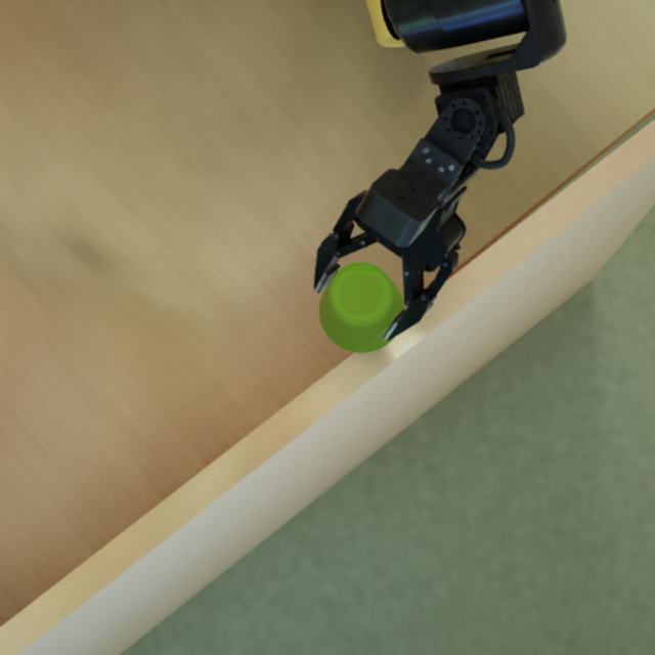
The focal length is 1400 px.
how far away is point [209, 190] from the camera in this shot
a. 1.38 m b. 2.82 m c. 1.97 m d. 0.96 m
Answer:
a
Work out how far point [586, 120] is from the camera's viewpoint.
a. 1.40 m b. 0.33 m c. 2.89 m d. 0.68 m
Answer:
a
In this photo, does point [64, 323] lie less than 0.7 m from the point the shot was taken from?
a. No b. Yes
Answer:
a
